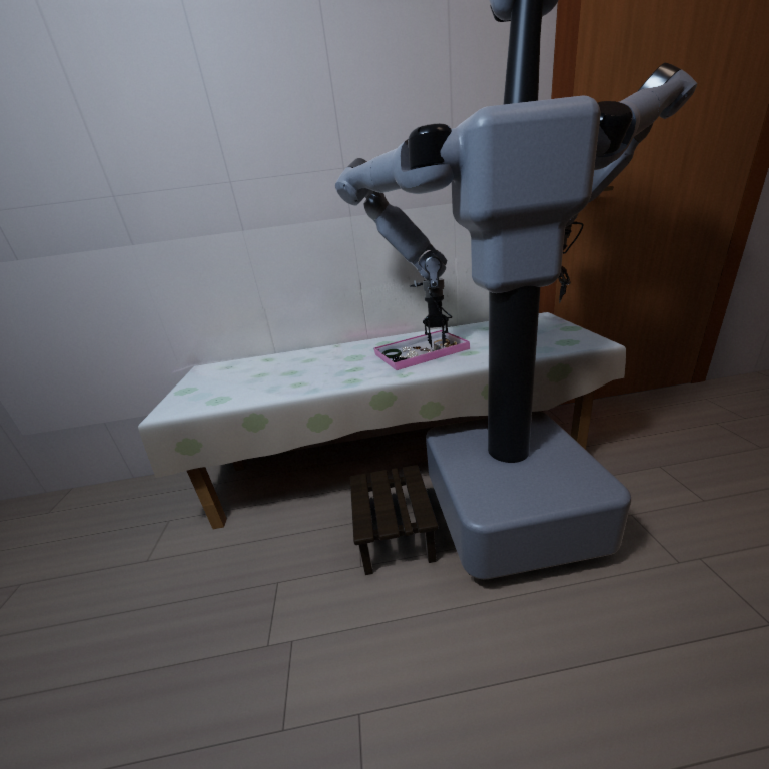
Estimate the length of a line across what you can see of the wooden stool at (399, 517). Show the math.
Physical size ≈ 24.8 cm
Edge pixels: (353, 526), (433, 511)
Size in pixels = sqrt((433 - 353)^2 + (526 - 511)^2) = 81 px
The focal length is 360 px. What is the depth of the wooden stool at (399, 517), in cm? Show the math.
Depth = focal length * physical size / size in pixels = 360 * 24.8 / 81 = 110.2 cm
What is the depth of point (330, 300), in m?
1.52
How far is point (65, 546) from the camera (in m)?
1.40
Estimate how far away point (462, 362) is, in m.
1.25
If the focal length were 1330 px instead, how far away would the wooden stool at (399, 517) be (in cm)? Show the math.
Depth = focal length * physical size / size in pixels = 1330 * 24.8 / 81 = 407.2 cm
